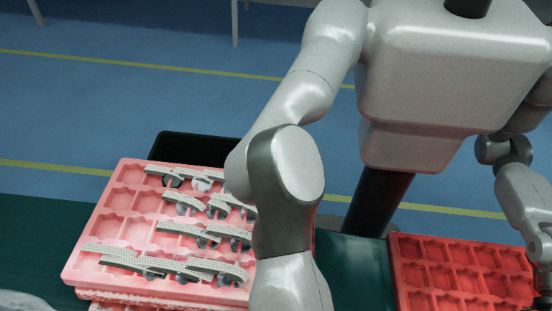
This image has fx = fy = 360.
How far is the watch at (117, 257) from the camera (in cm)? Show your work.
Actual size: about 19.3 cm
Edge pixels: (82, 246), (166, 274)
Size in the image = sqrt((166 - 82)^2 + (274 - 246)^2) = 89 px
Distance = focal length * actual size / size in the image = 360 * 19.3 / 89 = 78.1 cm
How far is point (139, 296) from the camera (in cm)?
75.8
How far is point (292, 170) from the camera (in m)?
0.41
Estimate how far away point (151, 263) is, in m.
0.75
